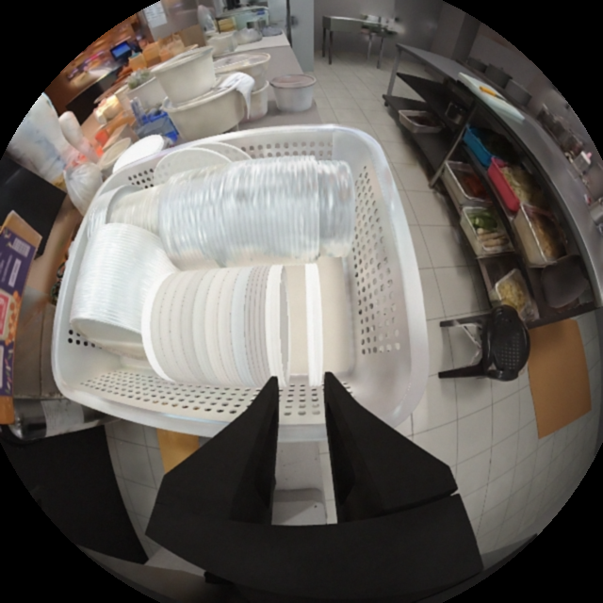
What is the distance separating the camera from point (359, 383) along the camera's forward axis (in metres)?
0.232

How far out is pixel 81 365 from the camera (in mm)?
204

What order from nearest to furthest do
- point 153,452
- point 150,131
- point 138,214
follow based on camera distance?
point 138,214
point 150,131
point 153,452

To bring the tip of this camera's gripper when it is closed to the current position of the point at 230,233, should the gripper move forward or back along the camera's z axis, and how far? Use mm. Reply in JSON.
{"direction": "forward", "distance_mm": 99}

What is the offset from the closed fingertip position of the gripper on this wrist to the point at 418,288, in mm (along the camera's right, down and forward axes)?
(102, -52, 72)

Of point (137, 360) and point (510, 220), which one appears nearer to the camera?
point (137, 360)

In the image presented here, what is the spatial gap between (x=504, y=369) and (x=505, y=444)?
34.54 inches

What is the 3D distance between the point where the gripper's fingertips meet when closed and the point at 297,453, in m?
0.852

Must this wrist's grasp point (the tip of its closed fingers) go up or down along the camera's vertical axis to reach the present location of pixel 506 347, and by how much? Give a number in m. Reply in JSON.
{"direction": "down", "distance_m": 0.154}

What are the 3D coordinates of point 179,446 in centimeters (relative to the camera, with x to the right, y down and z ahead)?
(-66.3, 78.5, 94.9)

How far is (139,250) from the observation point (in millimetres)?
198

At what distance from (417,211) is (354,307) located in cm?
140.6

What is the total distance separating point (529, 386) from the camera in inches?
38.25

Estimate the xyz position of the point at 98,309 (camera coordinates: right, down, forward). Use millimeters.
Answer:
(-200, 8, 163)

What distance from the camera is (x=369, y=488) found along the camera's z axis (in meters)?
0.037

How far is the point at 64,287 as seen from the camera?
0.193m

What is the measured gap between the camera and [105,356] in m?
0.252

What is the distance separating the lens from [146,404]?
16.8 centimetres

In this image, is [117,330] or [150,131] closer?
[117,330]

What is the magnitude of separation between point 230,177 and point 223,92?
0.210 metres

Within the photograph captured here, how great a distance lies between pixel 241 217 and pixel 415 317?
179mm

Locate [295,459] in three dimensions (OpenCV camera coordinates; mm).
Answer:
(-24, 618, 752)

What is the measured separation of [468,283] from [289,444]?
1.359m

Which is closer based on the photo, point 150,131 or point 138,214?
point 138,214

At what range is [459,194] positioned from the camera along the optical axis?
107.7cm

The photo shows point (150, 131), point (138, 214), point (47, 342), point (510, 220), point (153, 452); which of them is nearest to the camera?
point (138, 214)

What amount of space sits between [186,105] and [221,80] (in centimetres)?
7.9
